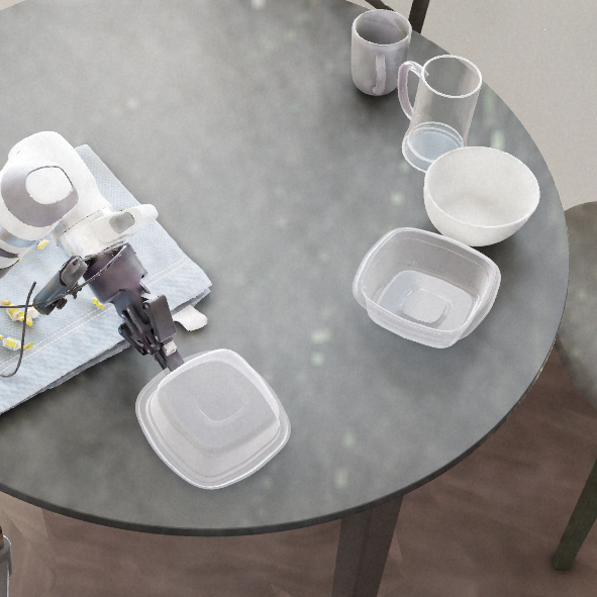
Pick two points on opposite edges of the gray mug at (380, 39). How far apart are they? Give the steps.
Physical size ≈ 12.9 cm
Edges: (371, 94), (385, 10)
Size in the image = √((385 − 371)² + (94 − 10)²) = 85 px
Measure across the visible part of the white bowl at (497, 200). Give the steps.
Physical size ≈ 16.4 cm
Edges: (424, 196), (539, 196)
Size in the image = 539 − 424 = 115 px
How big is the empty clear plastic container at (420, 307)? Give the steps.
Physical size ≈ 18.3 cm
Edges: (364, 256), (484, 316)
Size in the image = √((484 − 364)² + (316 − 256)²) = 134 px
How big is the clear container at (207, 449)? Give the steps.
Physical size ≈ 16.4 cm
Edges: (160, 457), (264, 379)
Size in the image = √((264 − 160)² + (457 − 379)²) = 130 px
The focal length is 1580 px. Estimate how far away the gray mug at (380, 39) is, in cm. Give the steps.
Distance from the camera = focal length × physical size / size in the image = 1580 × 12.9 / 85 = 239.8 cm
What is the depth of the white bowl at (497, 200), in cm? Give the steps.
Distance from the camera = focal length × physical size / size in the image = 1580 × 16.4 / 115 = 225.3 cm
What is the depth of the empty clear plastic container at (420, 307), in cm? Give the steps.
Distance from the camera = focal length × physical size / size in the image = 1580 × 18.3 / 134 = 215.8 cm
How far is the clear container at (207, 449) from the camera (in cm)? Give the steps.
Distance from the camera = focal length × physical size / size in the image = 1580 × 16.4 / 130 = 199.3 cm
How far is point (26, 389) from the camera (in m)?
2.05
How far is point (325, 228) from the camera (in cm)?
227.3
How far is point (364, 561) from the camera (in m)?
2.22
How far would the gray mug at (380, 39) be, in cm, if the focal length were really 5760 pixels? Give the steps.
Distance from the camera = focal length × physical size / size in the image = 5760 × 12.9 / 85 = 874.2 cm
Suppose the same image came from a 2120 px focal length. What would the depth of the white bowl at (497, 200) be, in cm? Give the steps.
Distance from the camera = focal length × physical size / size in the image = 2120 × 16.4 / 115 = 302.3 cm
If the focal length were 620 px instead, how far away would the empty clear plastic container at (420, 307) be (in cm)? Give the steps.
Distance from the camera = focal length × physical size / size in the image = 620 × 18.3 / 134 = 84.7 cm
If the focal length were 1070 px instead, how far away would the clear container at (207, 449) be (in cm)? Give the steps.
Distance from the camera = focal length × physical size / size in the image = 1070 × 16.4 / 130 = 135.0 cm
